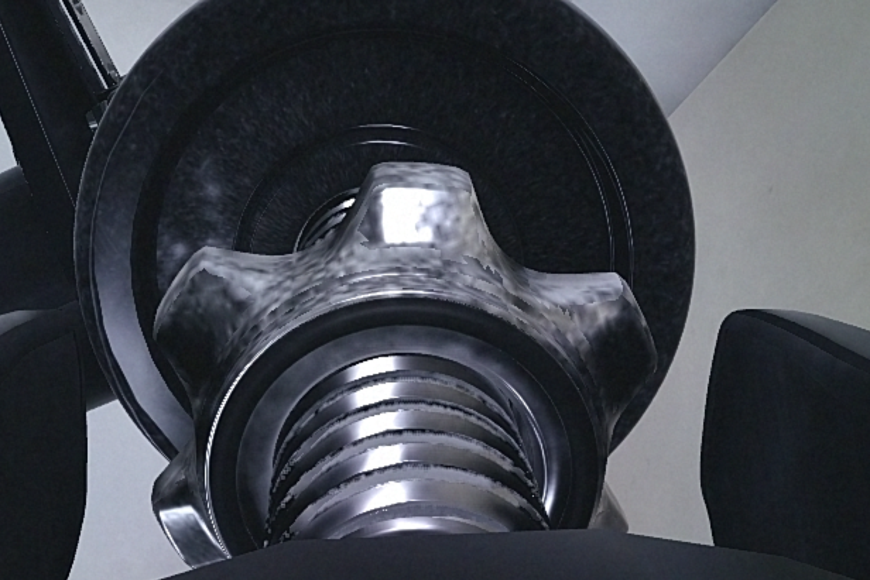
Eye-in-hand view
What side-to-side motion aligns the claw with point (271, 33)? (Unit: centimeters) It's 1.6 cm to the left.
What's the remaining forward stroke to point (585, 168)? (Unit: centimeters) Point (585, 168): 5.4 cm.
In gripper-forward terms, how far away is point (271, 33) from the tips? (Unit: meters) 0.054 m along the approach axis.
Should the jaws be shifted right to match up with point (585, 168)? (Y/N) Y
